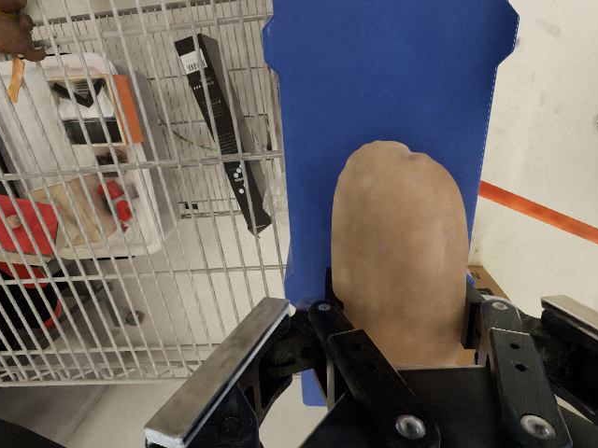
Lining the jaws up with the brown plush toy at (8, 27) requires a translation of 0.277 m to the left and 0.149 m up.
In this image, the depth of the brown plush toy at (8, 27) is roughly 0.253 m.
